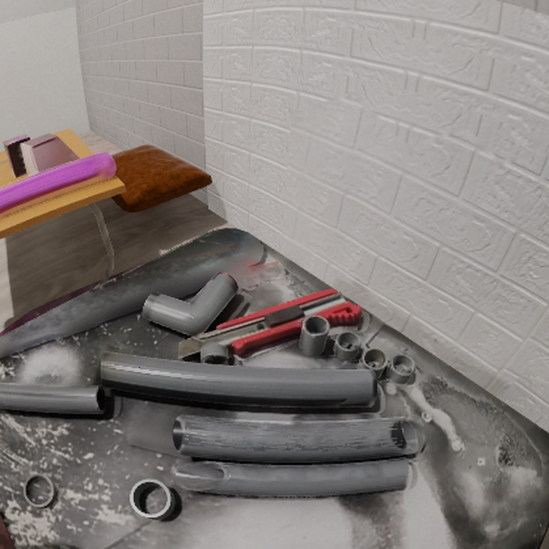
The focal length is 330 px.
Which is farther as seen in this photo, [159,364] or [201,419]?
[159,364]

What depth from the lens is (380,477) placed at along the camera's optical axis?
174 millimetres

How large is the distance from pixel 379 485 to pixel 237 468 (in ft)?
0.29

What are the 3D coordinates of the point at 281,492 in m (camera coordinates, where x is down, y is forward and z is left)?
(0.132, 0.171, -0.005)

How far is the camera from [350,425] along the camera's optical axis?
0.646 ft

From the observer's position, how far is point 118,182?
51.8 cm

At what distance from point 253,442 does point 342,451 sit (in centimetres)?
5.6

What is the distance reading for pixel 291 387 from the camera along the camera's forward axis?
218mm

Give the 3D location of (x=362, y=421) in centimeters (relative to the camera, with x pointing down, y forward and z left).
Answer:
(9.9, 20.1, -5.9)

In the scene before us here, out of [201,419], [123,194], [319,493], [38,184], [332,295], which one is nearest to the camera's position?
[319,493]

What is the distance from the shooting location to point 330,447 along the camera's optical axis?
0.19 metres

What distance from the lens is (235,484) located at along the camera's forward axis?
170 millimetres

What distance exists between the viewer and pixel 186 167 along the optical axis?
77.5cm

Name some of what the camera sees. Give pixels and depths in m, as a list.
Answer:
- thick grey pipe (184, 376): 0.218 m
- orange table (28, 215): 0.433 m
- grey slant-cut pipe (351, 478): 0.174 m

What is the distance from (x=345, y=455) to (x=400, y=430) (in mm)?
40

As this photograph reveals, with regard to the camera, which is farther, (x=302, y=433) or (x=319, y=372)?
(x=319, y=372)

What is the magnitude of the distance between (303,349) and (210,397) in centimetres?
8.9

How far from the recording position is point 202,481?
184 mm
